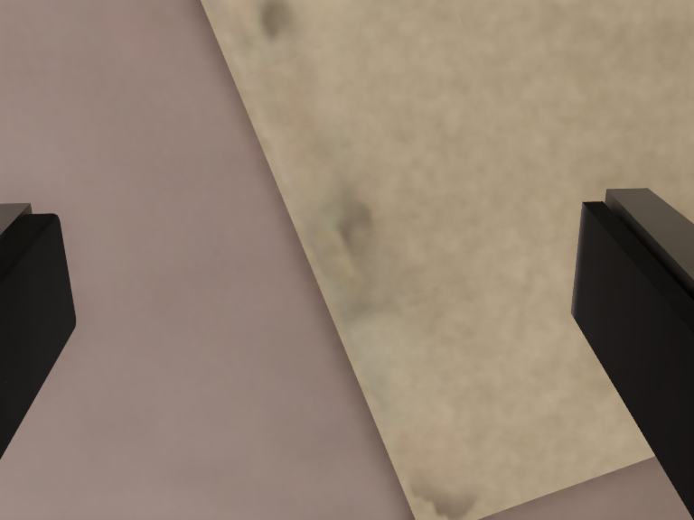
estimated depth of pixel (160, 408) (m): 0.144
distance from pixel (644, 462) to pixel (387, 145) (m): 0.073
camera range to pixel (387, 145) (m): 0.135
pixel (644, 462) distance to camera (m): 0.149
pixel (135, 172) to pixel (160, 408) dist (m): 0.041
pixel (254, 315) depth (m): 0.141
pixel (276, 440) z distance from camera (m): 0.146
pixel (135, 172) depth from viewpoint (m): 0.136
